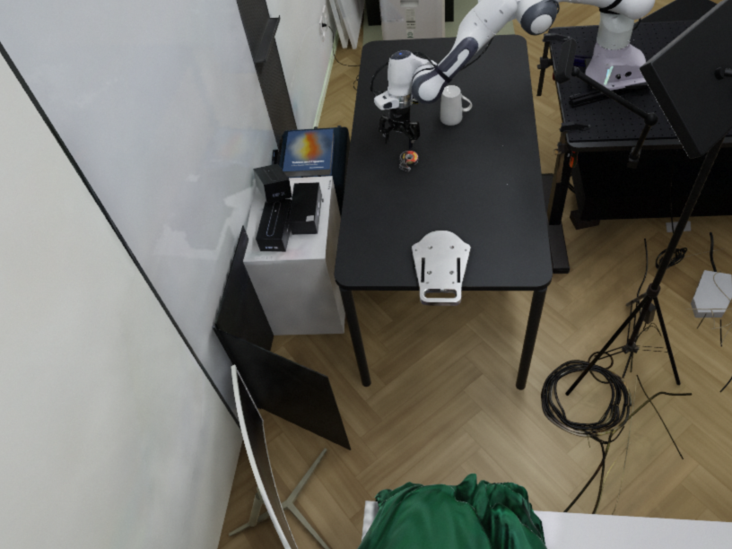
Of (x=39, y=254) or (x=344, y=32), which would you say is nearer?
(x=39, y=254)

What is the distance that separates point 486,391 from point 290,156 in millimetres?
1286

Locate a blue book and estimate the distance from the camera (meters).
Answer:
(313, 161), 2.818 meters

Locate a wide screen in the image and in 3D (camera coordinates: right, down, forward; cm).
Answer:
(265, 483), at (-32.7, 68.2, 216.6)

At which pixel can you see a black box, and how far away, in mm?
(308, 195), 2558 mm

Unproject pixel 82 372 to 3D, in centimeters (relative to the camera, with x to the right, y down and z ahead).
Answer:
(-65.2, 22.6, 152.5)

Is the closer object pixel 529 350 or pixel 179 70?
pixel 179 70

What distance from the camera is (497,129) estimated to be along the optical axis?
8.127 ft

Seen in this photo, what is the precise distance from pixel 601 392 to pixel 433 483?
760 millimetres

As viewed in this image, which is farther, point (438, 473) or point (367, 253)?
point (438, 473)

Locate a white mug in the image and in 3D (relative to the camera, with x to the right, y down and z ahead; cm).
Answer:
(451,97), at (31.3, -64.7, 241.6)

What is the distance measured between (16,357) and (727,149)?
290.2 centimetres

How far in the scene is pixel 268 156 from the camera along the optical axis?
113.14 inches

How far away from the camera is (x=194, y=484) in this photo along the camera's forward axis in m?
2.187

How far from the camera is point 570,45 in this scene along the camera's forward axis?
191.8 centimetres

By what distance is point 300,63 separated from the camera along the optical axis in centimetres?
334.2

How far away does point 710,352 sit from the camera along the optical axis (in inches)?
105.09

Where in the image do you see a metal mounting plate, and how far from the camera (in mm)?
(447, 243), 2161 mm

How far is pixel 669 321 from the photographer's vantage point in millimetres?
2771

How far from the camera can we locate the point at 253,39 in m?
2.623

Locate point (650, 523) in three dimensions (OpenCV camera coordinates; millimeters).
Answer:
(704, 615, 1639)

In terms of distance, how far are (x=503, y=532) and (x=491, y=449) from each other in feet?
3.191
